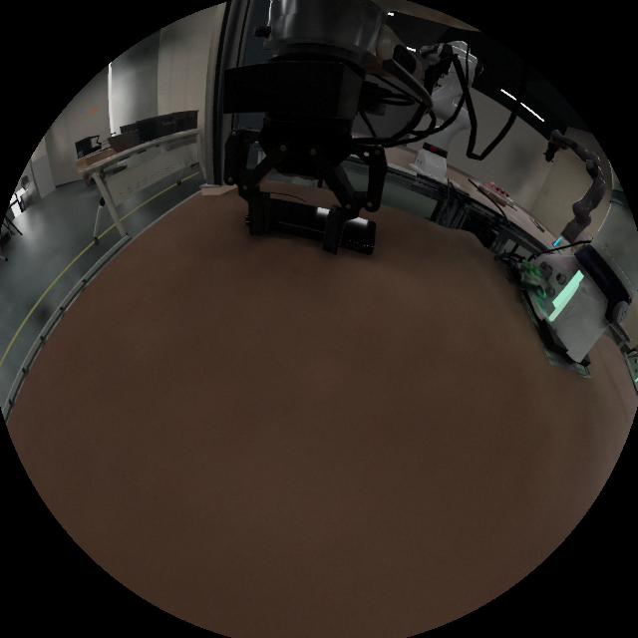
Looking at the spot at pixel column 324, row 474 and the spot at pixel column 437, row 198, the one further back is the spot at pixel column 437, row 198.
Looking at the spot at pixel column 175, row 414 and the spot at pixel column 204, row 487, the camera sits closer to the spot at pixel column 204, row 487.
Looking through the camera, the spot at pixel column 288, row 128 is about 14 cm away.
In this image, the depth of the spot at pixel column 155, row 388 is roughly 12 cm.
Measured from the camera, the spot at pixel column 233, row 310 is 17 cm away.
